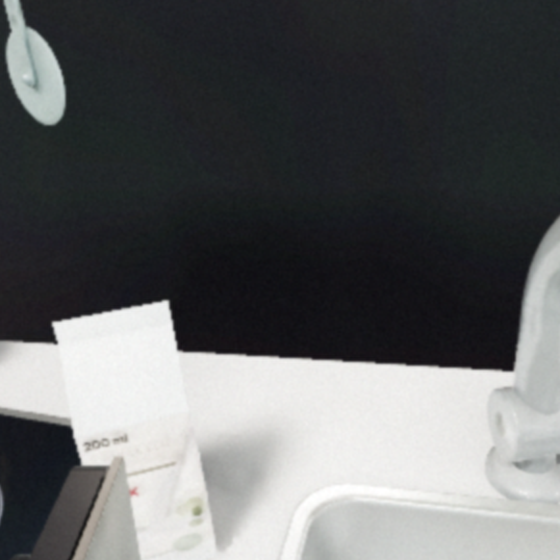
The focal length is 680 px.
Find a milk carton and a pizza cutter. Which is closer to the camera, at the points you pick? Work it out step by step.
Milk carton: pixel (122, 416), depth ≈ 22.9 cm
Pizza cutter: pixel (41, 99), depth ≈ 29.5 cm
Comparison: 22.9 < 29.5
Answer: milk carton
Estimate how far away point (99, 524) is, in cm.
9.0
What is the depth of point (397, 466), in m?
0.30
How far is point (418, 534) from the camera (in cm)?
28.4
